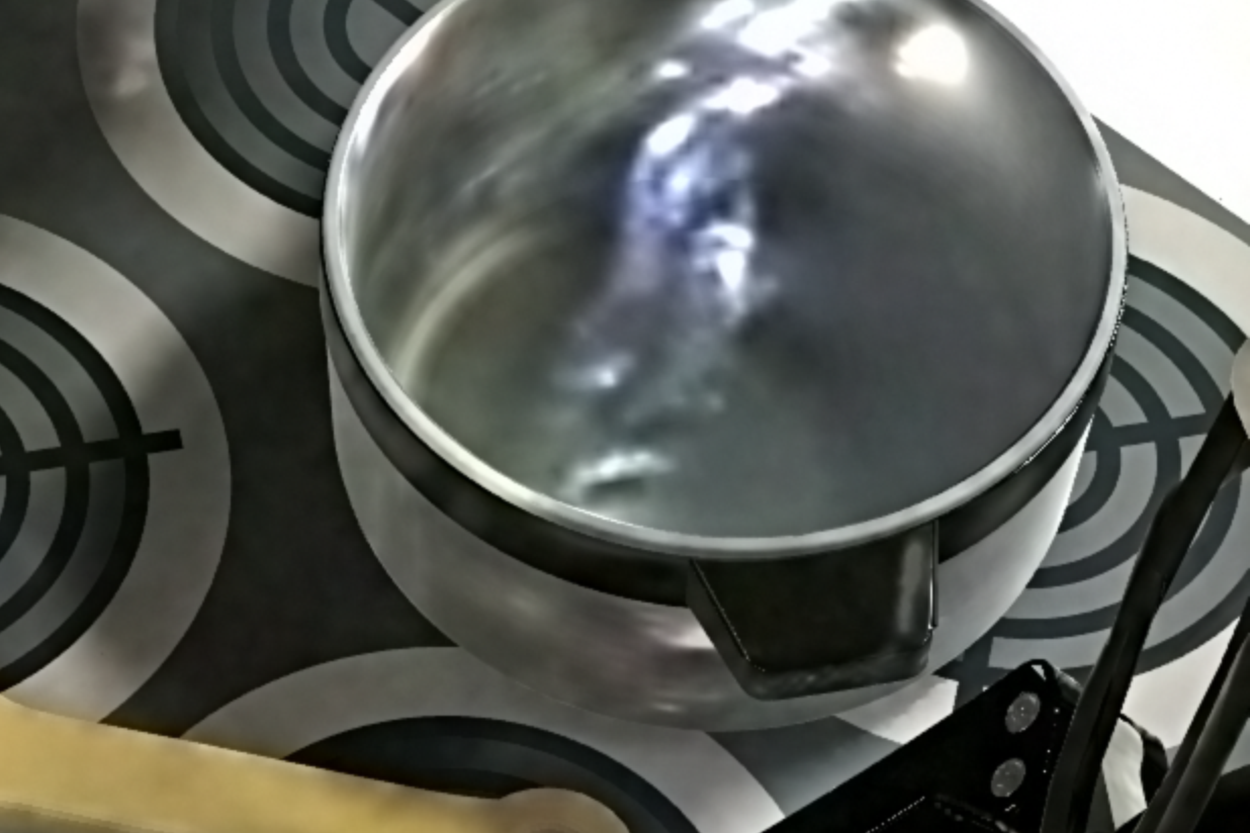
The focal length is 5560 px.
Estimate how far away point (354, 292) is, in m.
0.873
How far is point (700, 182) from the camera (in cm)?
91.6
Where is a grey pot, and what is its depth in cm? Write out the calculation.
Location: (680, 336)
Edges: (336, 137), (1069, 493)
Apparent span = √((1069 − 336)² + (493 − 137)²) = 815 px
Physical span ≈ 12.4 cm
Depth = focal length × physical span / apparent span = 5560 × 12.4 / 815 = 84.6 cm
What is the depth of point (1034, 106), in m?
0.863
